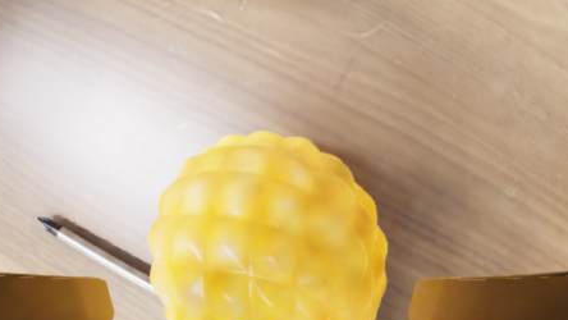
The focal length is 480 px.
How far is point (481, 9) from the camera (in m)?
0.216
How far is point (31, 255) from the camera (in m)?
0.226
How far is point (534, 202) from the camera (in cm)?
22.2
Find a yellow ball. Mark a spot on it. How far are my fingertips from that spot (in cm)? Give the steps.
Where the fingertips would meet: pixel (260, 299), depth ≈ 11.1 cm
Yellow ball: pixel (271, 232), depth ≈ 13.9 cm
Ahead = object depth − fingertip depth = 13.9 − 11.1 = 2.8 cm
Right of the fingertips ≈ 0.3 cm
Down from the fingertips ≈ -1.3 cm
Total distance = √(ahead² + right² + down²) = √(2.8² + 0.3² + (-1.3)²) = 3.1 cm
